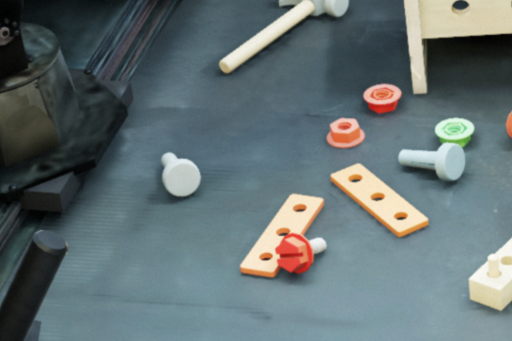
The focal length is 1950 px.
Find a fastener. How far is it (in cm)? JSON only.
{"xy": [178, 178], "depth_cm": 168.4}
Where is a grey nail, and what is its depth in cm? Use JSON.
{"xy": [450, 168], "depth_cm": 165.7}
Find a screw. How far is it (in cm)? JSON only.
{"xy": [301, 255], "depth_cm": 156.9}
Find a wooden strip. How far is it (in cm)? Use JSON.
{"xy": [269, 239], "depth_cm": 161.8}
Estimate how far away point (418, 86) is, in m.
1.790
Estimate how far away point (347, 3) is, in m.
1.932
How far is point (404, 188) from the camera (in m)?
1.670
